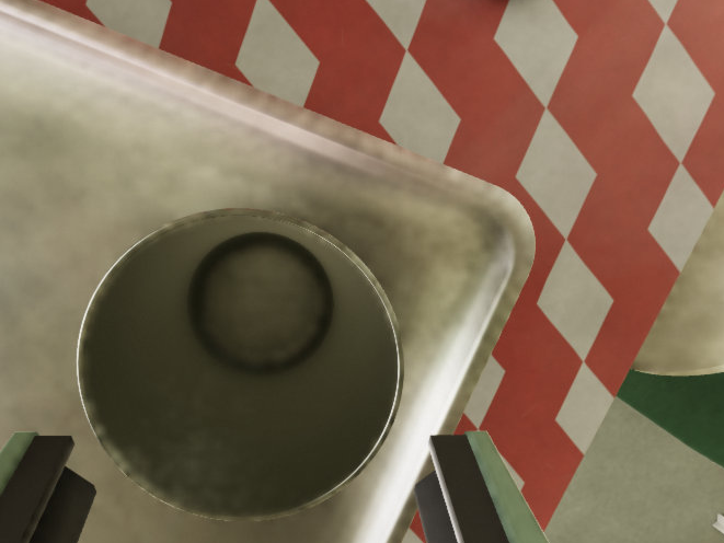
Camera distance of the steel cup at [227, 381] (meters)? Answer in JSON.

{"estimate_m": 0.141}

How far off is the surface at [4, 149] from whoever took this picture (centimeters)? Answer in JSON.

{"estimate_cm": 13.4}

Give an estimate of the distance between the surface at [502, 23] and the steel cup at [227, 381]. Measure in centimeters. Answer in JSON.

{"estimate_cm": 25.0}

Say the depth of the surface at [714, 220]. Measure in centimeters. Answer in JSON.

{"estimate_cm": 41.8}

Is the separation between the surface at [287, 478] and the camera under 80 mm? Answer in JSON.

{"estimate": false}

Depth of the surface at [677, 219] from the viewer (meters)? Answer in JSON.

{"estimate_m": 0.300}

